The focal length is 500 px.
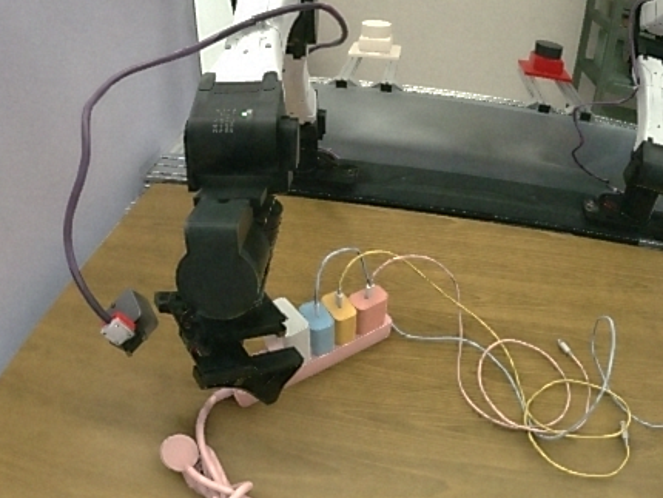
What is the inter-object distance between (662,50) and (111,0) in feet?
3.21

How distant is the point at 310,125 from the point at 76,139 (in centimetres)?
36.9

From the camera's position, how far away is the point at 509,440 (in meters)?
0.48

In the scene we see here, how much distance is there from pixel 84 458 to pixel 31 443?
0.241 feet

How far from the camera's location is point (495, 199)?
844 millimetres

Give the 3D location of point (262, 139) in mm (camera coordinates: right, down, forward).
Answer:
(-48, -78, 348)

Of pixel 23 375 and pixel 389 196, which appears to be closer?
pixel 23 375

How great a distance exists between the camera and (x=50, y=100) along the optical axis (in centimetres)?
61.8

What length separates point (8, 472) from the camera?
1.406 ft

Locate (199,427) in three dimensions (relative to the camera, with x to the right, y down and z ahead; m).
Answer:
(-0.132, 0.179, 0.468)

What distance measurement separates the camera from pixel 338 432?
49.7cm

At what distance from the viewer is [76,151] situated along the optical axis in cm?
70.1

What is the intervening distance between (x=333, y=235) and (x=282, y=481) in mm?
402

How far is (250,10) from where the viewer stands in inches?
16.44

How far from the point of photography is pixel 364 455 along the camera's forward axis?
0.47 metres

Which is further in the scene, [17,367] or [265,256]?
[17,367]
